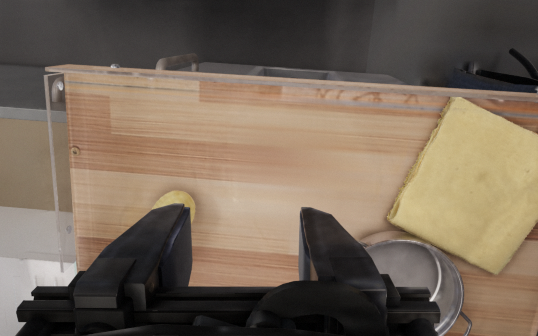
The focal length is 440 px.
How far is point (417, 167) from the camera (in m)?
0.341
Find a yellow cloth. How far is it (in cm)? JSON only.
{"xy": [468, 179], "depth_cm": 34.0}
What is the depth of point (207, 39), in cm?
84.0
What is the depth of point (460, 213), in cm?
34.7
